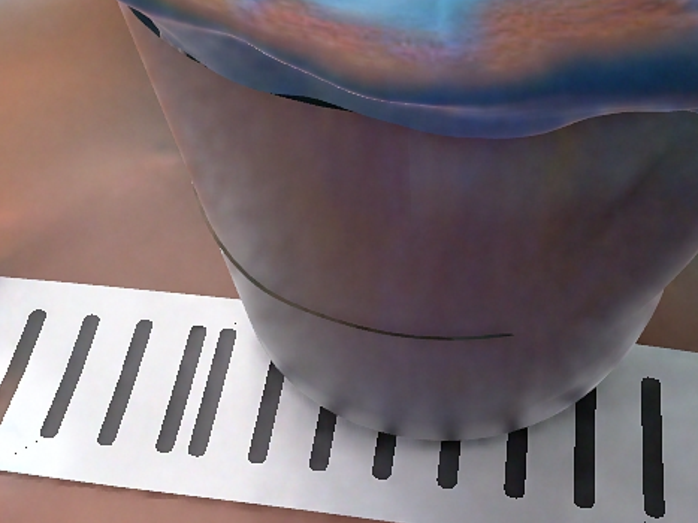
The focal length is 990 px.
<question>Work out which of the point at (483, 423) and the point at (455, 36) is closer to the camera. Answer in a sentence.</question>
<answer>Of the two, the point at (483, 423) and the point at (455, 36), the one nearest the camera is the point at (455, 36).</answer>
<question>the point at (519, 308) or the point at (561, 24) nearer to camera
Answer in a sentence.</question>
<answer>Looking at the point at (519, 308) and the point at (561, 24), the camera sits closer to the point at (561, 24).</answer>
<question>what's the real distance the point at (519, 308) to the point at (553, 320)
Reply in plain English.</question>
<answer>Straight-line distance, the point at (519, 308) to the point at (553, 320): 32 millimetres.</answer>
